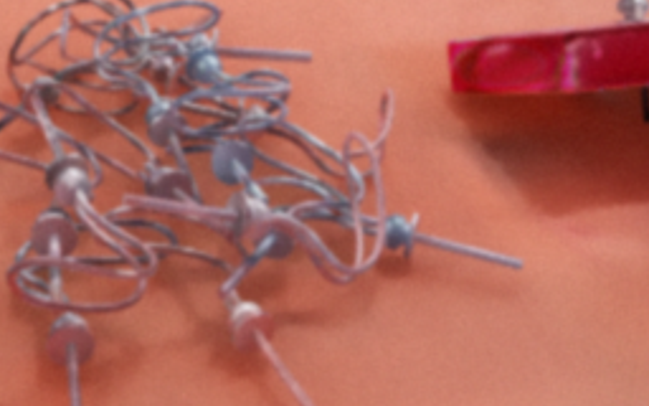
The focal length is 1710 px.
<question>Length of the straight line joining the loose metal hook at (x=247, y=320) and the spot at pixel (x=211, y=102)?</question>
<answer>8.9 cm.</answer>
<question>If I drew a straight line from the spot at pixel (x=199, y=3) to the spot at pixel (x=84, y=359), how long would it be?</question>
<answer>10.2 cm.</answer>
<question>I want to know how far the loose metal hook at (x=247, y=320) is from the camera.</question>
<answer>31.9 cm.</answer>
